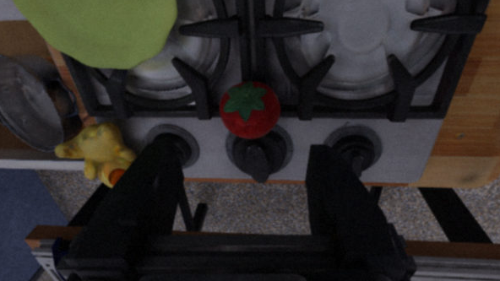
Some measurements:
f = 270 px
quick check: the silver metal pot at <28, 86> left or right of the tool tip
left
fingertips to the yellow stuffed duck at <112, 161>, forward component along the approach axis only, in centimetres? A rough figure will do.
8 cm
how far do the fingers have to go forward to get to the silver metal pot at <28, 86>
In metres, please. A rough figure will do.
0.17 m
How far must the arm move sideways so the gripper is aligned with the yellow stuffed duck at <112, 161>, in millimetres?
left 118 mm
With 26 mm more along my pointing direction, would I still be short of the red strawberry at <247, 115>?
yes
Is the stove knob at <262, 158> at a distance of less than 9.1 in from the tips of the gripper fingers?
yes
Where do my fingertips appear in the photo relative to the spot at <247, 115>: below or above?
below
